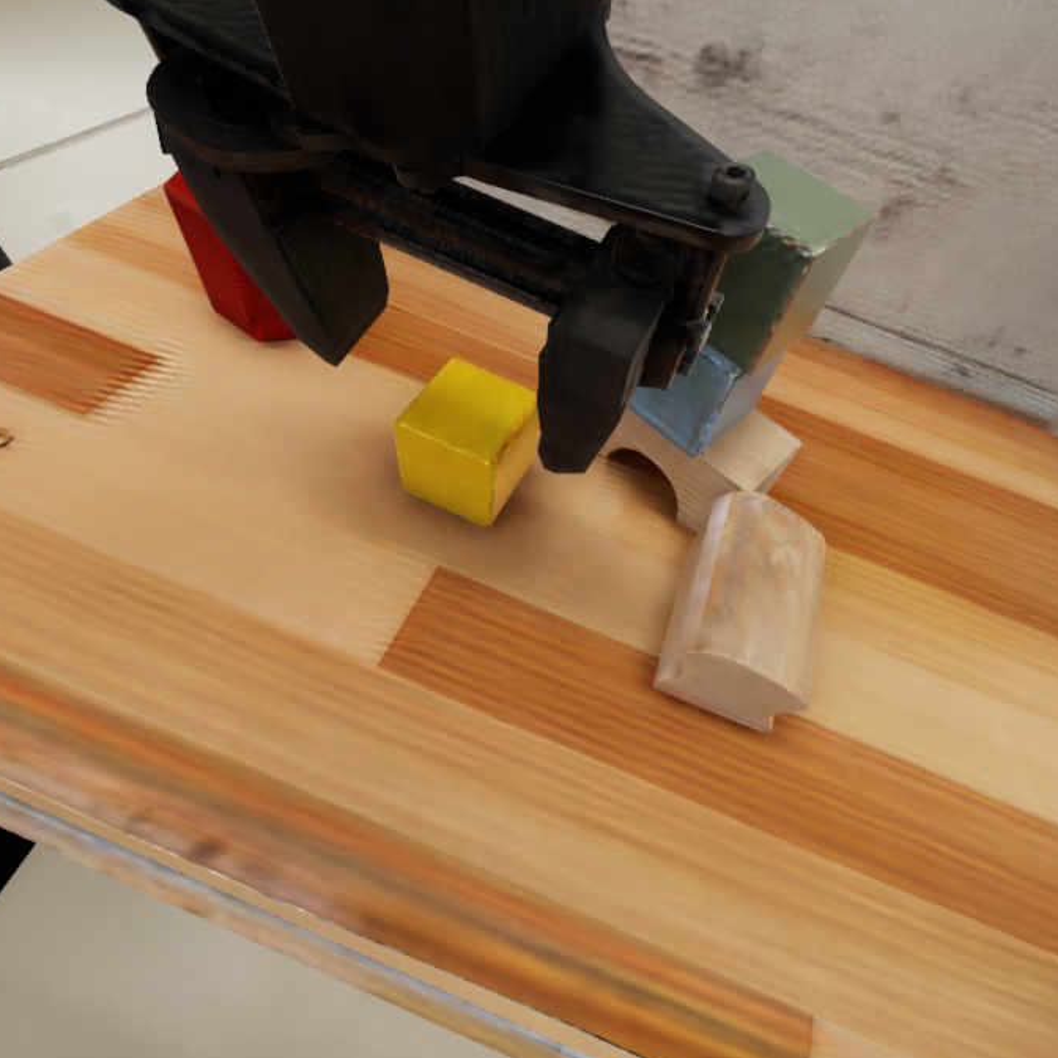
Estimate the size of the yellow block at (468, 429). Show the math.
Actual size ~ 4.0 cm
Edge pixels: (435, 503), (493, 374)
Size in the image = sqrt((493 - 435)**2 + (503 - 374)**2) = 141 px
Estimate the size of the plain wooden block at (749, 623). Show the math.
Actual size ~ 5.6 cm
Edge pixels: (724, 716), (783, 505)
Size in the image = sqrt((783 - 724)**2 + (716 - 505)**2) = 219 px
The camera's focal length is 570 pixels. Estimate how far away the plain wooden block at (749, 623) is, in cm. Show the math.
Distance = focal length * actual size / size in the image = 570 * 5.6 / 219 = 14.6 cm
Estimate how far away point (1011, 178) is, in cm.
18.4
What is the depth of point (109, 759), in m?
0.12
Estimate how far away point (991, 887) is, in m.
0.14
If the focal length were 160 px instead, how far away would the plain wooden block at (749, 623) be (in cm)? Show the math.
Distance = focal length * actual size / size in the image = 160 * 5.6 / 219 = 4.1 cm
